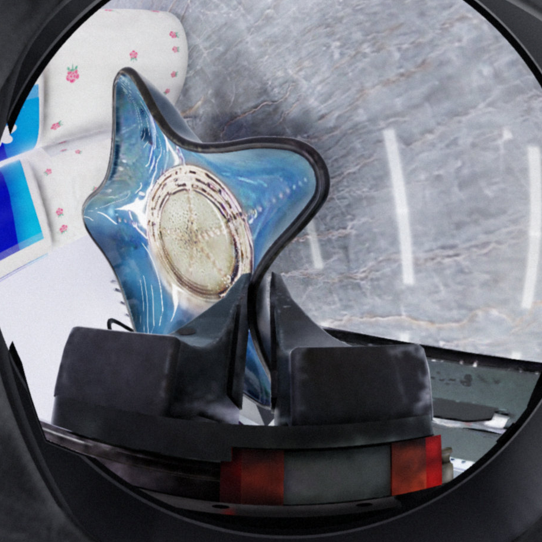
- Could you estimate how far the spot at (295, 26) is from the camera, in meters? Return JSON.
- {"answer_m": 0.123}
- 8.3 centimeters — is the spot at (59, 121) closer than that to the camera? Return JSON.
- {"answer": false}
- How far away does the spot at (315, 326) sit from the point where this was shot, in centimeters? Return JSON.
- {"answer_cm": 8.8}
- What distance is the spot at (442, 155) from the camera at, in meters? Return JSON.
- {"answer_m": 0.114}
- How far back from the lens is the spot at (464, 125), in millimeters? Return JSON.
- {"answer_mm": 100}
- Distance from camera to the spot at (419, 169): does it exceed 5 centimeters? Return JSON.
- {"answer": true}
